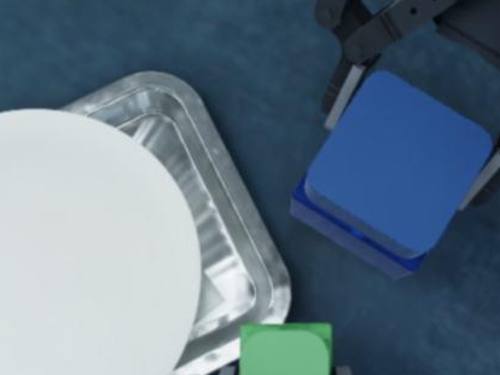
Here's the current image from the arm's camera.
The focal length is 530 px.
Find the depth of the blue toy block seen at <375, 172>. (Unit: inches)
The blue toy block seen at <375, 172> sits 8.4 in from the camera.
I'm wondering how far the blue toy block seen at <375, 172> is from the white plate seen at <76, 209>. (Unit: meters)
In the real scene, the white plate seen at <76, 209> and the blue toy block seen at <375, 172> are separated by 0.205 m, point to point.
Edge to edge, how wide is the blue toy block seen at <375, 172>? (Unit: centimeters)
The true width of the blue toy block seen at <375, 172> is 6.0 cm.
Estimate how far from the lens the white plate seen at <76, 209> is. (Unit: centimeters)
The white plate seen at <76, 209> sits 33.2 cm from the camera.
